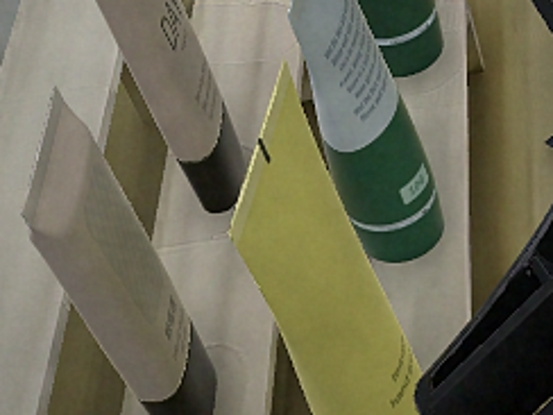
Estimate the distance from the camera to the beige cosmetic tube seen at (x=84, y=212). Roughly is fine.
It's 36 centimeters away.
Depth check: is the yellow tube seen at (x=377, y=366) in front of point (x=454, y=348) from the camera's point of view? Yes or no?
No
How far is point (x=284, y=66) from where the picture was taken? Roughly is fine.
Somewhere near 36 centimeters.
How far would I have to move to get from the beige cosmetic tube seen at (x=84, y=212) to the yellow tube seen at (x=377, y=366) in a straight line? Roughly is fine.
Approximately 9 centimeters.
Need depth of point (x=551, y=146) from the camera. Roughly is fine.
It's about 57 centimeters away.
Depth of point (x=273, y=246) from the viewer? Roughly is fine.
Looks like 35 centimeters.
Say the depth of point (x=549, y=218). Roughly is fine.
Maybe 31 centimeters.
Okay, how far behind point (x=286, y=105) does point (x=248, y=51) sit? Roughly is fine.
Approximately 18 centimeters.
